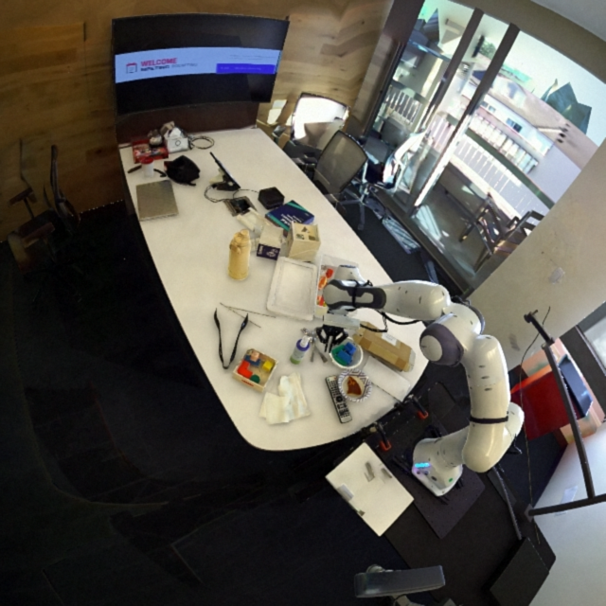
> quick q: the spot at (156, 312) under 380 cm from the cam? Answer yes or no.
Yes.
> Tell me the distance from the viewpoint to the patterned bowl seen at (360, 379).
131 cm.
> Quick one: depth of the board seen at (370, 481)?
92 cm.
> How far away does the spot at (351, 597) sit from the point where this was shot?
127 cm.
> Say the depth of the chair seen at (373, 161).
253 cm.
